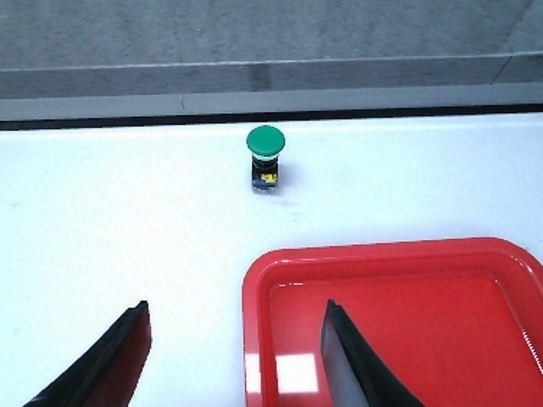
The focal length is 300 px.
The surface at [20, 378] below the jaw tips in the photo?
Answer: Yes.
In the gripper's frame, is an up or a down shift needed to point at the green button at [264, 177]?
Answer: down
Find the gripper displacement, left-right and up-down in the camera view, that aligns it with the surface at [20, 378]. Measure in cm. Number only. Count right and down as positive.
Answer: (-18.1, +14.4)
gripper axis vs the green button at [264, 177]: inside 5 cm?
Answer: Yes.
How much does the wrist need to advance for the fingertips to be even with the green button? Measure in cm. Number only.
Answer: 18.7
